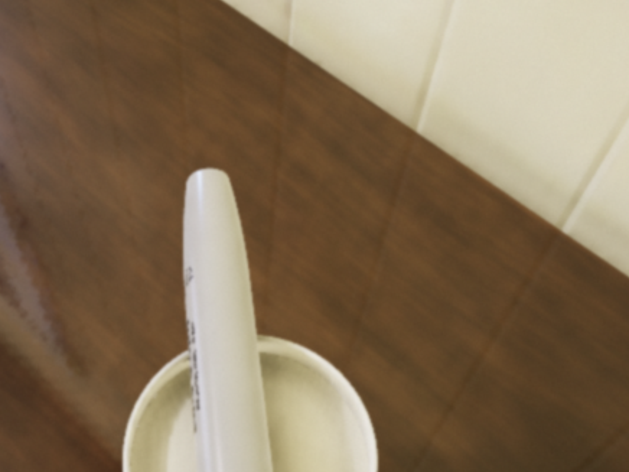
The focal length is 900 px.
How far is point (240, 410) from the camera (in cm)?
19.6
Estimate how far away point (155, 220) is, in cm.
37.3
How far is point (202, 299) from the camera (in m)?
0.212
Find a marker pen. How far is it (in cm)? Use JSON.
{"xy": [227, 438], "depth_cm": 19.3}
